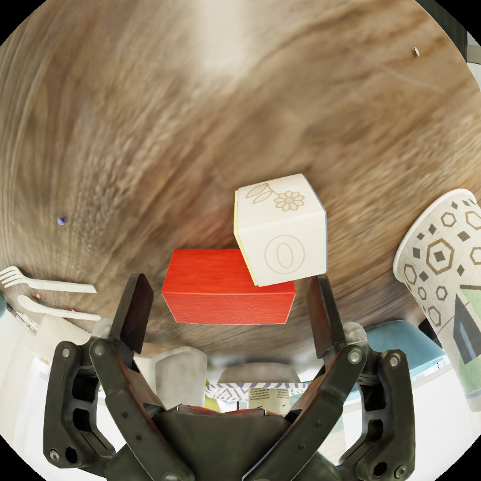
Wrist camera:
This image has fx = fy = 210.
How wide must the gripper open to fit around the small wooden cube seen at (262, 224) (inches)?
1.2 inches
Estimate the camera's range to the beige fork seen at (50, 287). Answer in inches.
5.2 inches
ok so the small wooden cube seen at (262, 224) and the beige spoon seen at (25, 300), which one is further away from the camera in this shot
the beige spoon
